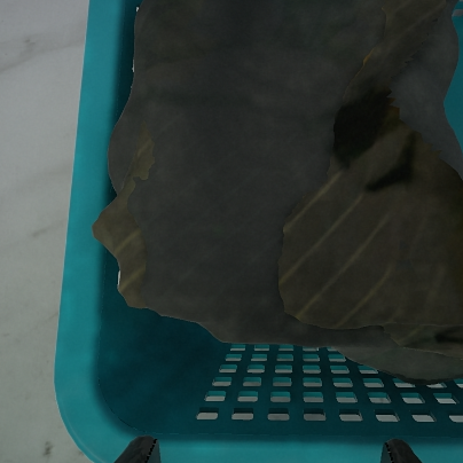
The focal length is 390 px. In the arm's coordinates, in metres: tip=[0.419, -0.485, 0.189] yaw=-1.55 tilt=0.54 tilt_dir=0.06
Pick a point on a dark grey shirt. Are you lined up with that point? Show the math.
Dark grey shirt: pixel (260, 186)
Spot straight below the gripper: (272, 359)
Gap right in the picture ~ -0.004 m
Gap up in the picture ~ 0.070 m
Picture right, in the arm's axes = (cos(yaw), sin(yaw)) = (cos(-1.55), sin(-1.55)) = (0.021, -1.000)
Picture up, in the arm's axes = (-sin(yaw), cos(yaw)) = (1.000, 0.021)
Move = gap right * picture right + gap up * picture up = -0.004 * (0.021, -1.000) + 0.070 * (1.000, 0.021) = (0.070, 0.005) m
New position = tip + move = (0.419, -0.485) + (0.070, 0.005) = (0.489, -0.480) m
Length of the move = sqrt(0.070**2 + 0.005**2) = 0.070 m
Lined up (within 0.02 m)? 0.070 >= 0.02, so no
